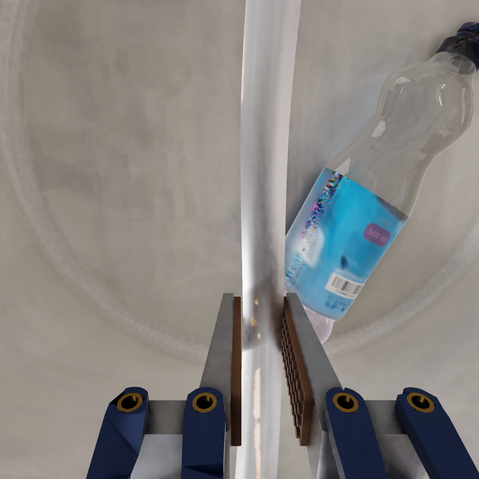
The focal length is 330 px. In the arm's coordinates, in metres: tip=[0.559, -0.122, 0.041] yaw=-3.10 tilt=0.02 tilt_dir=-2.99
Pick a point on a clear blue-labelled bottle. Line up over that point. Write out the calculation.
Clear blue-labelled bottle: pixel (418, 110)
Spot straight below the gripper: (246, 225)
Offset right in the image ≈ 0.098 m
Offset up in the image ≈ 0.085 m
Image right, in the arm's axes = (cos(yaw), sin(yaw)) = (cos(-3.10), sin(-3.10)) = (-0.999, -0.042)
Image up, in the arm's axes = (-sin(yaw), cos(yaw)) = (0.042, -0.999)
Move = offset right × image right + offset up × image up = 0.098 × (-0.999, -0.042) + 0.085 × (0.042, -0.999) = (-0.094, -0.089) m
Target = tip + move = (0.559, -0.122) + (-0.094, -0.089) = (0.465, -0.211) m
Distance to move = √((-0.094)² + (-0.089)²) = 0.129 m
Lined up before the move (within 0.02 m)? 0.129 ≥ 0.02, so no
